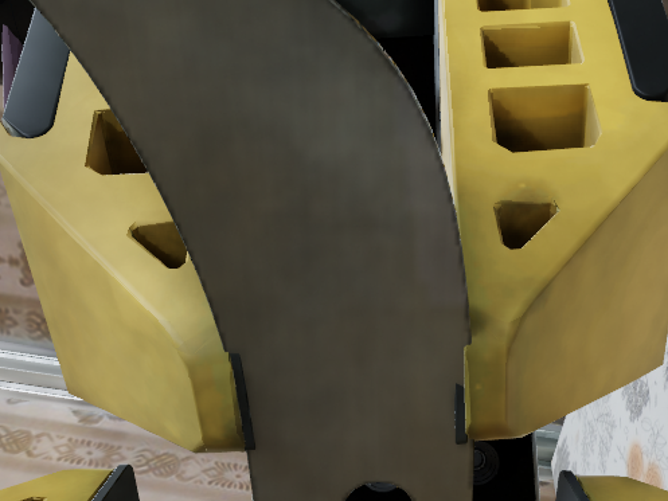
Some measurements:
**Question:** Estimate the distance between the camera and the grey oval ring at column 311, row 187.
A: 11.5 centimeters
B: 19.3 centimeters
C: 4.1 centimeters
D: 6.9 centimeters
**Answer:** D

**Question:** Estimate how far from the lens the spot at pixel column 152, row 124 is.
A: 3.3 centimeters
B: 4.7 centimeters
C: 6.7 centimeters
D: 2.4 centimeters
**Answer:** C

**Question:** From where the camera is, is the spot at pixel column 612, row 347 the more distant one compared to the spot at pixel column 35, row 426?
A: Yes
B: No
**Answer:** B

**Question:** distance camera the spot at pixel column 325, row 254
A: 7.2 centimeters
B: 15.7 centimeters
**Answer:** A

